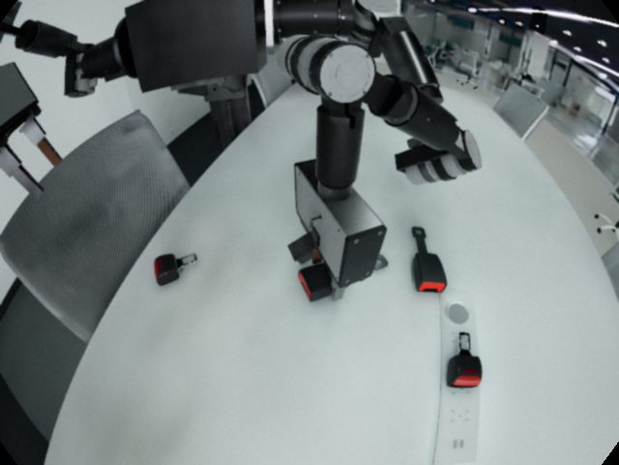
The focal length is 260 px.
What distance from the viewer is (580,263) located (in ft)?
1.351

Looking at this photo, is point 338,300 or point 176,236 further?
point 176,236

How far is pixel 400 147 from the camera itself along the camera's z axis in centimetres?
73.8

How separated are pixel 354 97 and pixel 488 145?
3.096 feet

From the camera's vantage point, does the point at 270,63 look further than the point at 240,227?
Yes

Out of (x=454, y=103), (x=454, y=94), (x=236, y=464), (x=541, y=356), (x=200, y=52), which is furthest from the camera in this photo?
(x=454, y=94)

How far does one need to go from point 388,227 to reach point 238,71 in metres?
0.495

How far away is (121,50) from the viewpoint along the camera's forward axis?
1.337ft

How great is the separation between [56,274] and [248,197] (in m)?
0.440

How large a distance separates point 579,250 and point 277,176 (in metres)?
0.896

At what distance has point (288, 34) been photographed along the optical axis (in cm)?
48.3

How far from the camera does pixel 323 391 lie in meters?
0.298

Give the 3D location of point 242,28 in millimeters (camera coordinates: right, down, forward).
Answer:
(-150, -454, 434)

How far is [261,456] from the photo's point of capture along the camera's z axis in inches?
9.18

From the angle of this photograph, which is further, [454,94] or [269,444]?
[454,94]

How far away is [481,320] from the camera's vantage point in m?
0.354

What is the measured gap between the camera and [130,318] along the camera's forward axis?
0.357 meters

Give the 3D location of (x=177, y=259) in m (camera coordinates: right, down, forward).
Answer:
(-0.243, 0.049, 0.429)

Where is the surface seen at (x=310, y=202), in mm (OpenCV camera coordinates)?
(2, -34, 298)

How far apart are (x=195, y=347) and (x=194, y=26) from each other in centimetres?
65.4

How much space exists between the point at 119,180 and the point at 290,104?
0.782m

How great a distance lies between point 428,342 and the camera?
0.338 m

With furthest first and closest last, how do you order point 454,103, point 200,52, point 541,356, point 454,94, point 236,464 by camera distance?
1. point 454,94
2. point 454,103
3. point 200,52
4. point 541,356
5. point 236,464
